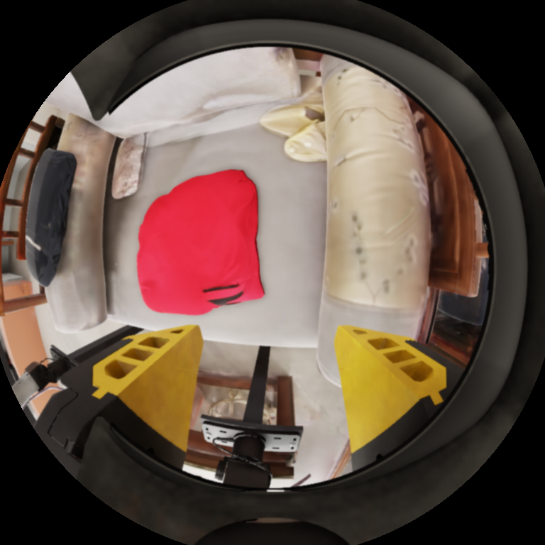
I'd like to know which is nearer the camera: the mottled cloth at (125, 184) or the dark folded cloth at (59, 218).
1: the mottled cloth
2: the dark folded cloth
2: the dark folded cloth
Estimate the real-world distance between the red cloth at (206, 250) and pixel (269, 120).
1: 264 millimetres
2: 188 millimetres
1: 264 millimetres
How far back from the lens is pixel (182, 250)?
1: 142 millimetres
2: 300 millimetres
2: 300 millimetres
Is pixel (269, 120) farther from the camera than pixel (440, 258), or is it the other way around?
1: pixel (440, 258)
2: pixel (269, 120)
2: pixel (269, 120)
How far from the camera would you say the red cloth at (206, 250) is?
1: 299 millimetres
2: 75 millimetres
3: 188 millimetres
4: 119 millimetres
1: 299 millimetres
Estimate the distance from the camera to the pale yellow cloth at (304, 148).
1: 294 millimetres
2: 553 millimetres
1: 294 millimetres
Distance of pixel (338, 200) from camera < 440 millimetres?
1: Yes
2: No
1: Yes
